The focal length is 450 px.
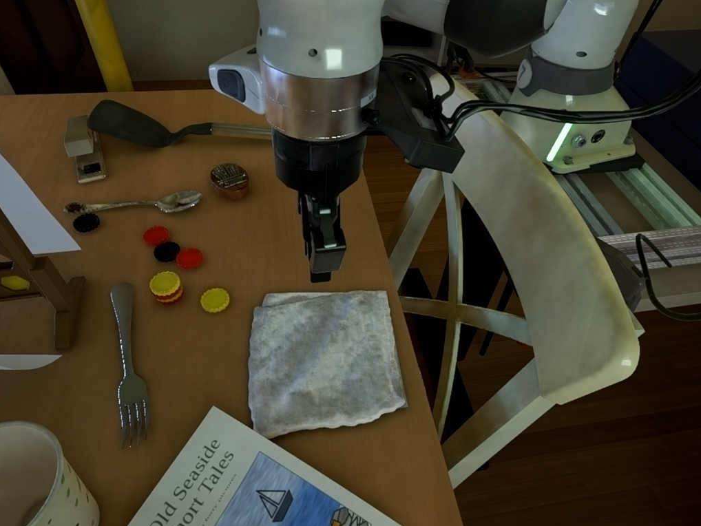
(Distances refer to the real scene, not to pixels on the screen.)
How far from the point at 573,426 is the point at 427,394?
0.402 meters

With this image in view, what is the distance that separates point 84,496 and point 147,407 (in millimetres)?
102

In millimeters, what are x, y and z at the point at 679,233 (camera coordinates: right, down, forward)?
(447, -41, 607)

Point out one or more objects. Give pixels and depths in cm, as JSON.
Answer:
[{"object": "white chair", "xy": [581, 361], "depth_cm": 33.9}, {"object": "brown game board", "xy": [59, 290], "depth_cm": 46.6}, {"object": "folded white towel", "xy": [301, 387], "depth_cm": 45.2}, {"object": "black spatula", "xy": [116, 120], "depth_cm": 70.5}, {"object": "silver utensil", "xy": [128, 396], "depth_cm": 44.2}, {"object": "yellow disc", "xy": [220, 299], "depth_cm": 52.5}]

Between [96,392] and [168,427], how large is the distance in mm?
87

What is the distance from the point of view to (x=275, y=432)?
42.1 cm

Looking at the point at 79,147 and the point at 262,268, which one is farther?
the point at 79,147

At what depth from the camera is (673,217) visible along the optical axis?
63.1 centimetres

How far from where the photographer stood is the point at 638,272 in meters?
0.492

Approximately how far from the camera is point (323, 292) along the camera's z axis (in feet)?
1.762

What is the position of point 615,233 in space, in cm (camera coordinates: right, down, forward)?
(35.9, -4.0, 60.3)

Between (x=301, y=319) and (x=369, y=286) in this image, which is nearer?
(x=301, y=319)

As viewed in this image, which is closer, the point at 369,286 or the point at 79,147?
the point at 369,286

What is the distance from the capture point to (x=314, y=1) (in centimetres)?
25.1

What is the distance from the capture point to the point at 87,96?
32.33 inches

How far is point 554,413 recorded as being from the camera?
4.058 ft

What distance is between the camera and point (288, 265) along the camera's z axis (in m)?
0.570

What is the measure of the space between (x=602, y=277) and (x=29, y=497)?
49.8 cm
